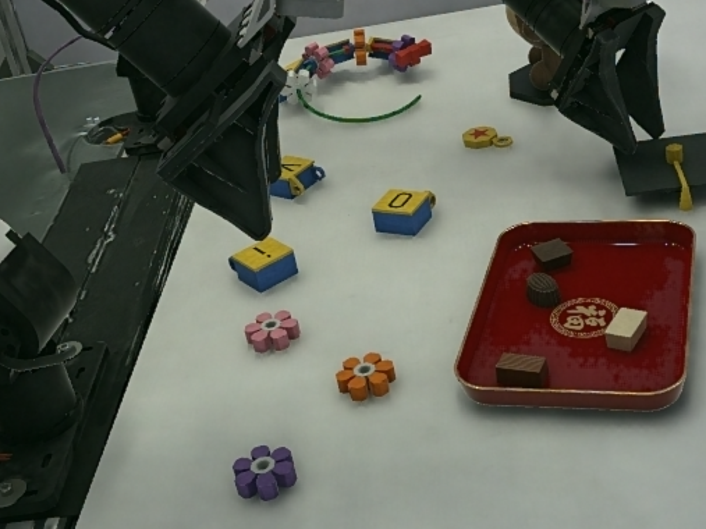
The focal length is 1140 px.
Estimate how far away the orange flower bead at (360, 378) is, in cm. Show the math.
Real size ≈ 4.4 cm
Opposite edges: (338, 384), (394, 369)
Size in the image = sqrt((394 - 338)^2 + (384 - 369)^2) = 58 px
Depth = focal length * real size / size in the image = 1140 * 4.4 / 58 = 86.5 cm
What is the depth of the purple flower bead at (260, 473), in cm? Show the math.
Real size ≈ 4.2 cm
Opposite edges: (234, 480), (293, 465)
Size in the image = sqrt((293 - 234)^2 + (480 - 465)^2) = 61 px
Depth = focal length * real size / size in the image = 1140 * 4.2 / 61 = 78.5 cm
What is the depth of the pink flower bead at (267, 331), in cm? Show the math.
Real size ≈ 4.6 cm
Opposite edges: (245, 335), (299, 327)
Size in the image = sqrt((299 - 245)^2 + (335 - 327)^2) = 55 px
Depth = focal length * real size / size in the image = 1140 * 4.6 / 55 = 95.3 cm
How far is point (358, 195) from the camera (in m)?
1.170
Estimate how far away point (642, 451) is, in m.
0.767
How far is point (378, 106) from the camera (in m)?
1.366
